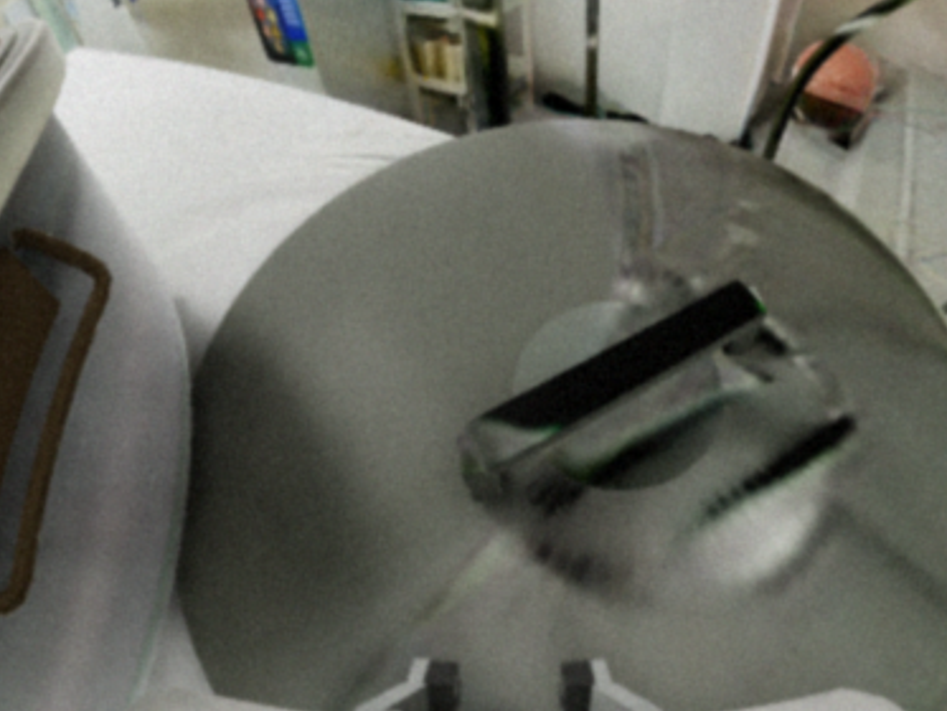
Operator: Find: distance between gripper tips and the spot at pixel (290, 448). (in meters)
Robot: The gap is 0.138 metres.
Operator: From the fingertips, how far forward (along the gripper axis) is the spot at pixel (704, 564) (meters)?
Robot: It's 0.030 metres.
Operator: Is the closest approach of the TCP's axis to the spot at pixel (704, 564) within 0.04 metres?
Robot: No.
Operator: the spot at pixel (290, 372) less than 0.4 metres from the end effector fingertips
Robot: Yes.
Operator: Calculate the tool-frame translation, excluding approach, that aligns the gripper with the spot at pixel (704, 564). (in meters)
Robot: Move the gripper 0.074 metres right and 0.026 metres up.
